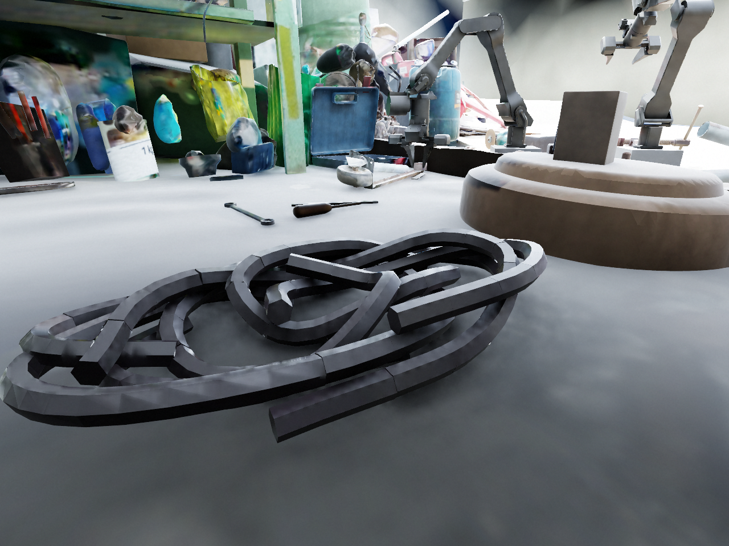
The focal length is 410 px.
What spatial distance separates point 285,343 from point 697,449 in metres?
0.301

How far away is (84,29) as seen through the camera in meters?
1.375

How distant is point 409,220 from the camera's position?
0.807 metres

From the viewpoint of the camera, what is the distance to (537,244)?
0.440 metres

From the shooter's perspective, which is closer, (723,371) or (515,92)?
(723,371)

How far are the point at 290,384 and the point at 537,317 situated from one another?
27.9 centimetres

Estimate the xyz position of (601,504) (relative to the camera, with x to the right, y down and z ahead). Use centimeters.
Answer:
(12.5, 12.3, 21.8)

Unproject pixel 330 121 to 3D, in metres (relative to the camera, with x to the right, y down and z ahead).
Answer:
(-0.133, -0.596, 1.619)

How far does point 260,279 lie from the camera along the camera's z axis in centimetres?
44.1

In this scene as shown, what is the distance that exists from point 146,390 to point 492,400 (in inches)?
8.98

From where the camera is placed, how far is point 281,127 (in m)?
1.544

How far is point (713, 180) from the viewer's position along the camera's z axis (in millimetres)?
600

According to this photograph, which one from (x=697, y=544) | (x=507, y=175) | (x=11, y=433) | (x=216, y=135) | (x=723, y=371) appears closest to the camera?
(x=697, y=544)

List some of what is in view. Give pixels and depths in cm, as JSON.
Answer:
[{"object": "light grey cylinder", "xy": [712, 135], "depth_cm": 82.2}, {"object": "blue tool case", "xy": [325, 131], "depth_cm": 162.5}, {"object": "dark grey hose", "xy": [181, 311], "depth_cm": 37.2}]

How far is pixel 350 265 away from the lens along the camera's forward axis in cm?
50.1

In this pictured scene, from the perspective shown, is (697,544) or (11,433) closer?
(697,544)

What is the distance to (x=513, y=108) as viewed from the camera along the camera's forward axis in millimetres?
1280

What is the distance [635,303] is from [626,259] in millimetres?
124
